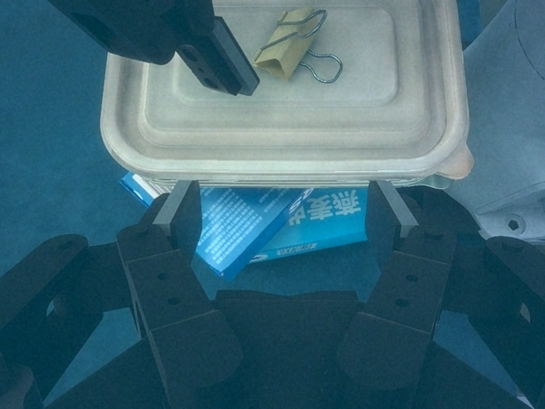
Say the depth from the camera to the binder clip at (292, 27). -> Maybe 194 mm.
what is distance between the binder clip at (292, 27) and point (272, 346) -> I'd say 159 mm.
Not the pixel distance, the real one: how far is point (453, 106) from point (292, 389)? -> Roughly 175 mm in a straight line.
